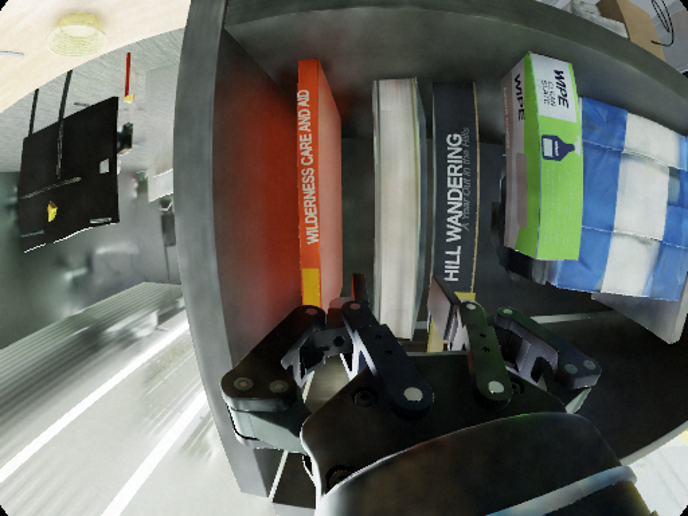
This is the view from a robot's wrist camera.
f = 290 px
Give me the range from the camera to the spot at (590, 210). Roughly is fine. The distance from the camera to the spot at (590, 210) is 18 centimetres.
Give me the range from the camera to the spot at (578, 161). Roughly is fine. The distance from the camera to the spot at (578, 161) is 13 centimetres.
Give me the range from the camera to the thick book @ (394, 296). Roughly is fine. The distance from the camera to the thick book @ (394, 296) is 23 centimetres.
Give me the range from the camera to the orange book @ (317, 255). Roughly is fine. The distance from the camera to the orange book @ (317, 255) is 19 centimetres.
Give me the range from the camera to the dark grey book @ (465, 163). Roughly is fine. The distance from the camera to the dark grey book @ (465, 163) is 20 centimetres.
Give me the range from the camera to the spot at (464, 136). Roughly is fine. The distance from the camera to the spot at (464, 136) is 20 centimetres.
